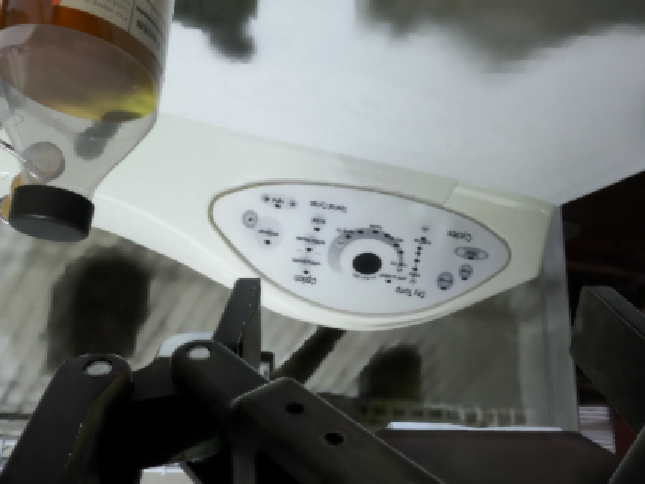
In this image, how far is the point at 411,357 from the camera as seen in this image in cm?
93.9

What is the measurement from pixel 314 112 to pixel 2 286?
1.741 feet

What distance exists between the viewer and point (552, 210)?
677 mm

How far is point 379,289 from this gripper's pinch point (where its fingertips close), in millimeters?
454

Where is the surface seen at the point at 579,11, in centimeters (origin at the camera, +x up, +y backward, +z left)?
(14.7, -36.5, -16.4)

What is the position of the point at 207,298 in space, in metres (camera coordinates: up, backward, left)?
(-0.086, -0.844, 0.175)

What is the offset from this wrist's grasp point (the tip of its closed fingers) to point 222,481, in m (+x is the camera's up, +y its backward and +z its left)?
(-0.032, 0.061, 0.046)

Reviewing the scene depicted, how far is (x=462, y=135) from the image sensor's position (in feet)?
1.730

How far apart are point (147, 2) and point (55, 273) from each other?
0.646 metres

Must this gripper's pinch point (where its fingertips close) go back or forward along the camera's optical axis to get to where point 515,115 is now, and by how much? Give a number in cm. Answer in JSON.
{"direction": "forward", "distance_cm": 32.2}

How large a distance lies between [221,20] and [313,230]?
0.249 meters

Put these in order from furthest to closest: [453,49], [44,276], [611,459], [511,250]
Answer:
1. [44,276]
2. [511,250]
3. [453,49]
4. [611,459]

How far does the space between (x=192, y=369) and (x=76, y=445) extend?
0.025 meters

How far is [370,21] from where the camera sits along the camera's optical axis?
38.0 cm

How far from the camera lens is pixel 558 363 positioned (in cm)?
101.8

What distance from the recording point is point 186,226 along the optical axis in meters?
0.534

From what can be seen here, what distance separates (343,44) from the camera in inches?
15.89

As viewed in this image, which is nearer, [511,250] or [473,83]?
[473,83]

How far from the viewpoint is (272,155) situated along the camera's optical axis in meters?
0.550

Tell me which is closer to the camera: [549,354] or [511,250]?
[511,250]

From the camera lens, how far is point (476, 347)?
38.90 inches

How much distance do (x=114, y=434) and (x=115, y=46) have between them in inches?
6.29

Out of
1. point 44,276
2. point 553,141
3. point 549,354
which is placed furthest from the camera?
point 549,354

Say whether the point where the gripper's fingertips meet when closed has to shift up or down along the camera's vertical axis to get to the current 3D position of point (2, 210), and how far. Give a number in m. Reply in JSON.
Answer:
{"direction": "up", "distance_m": 0.036}

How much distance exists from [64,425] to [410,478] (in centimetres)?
5.4

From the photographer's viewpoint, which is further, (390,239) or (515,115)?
(390,239)

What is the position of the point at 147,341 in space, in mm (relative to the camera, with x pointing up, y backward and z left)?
(-143, -797, 253)
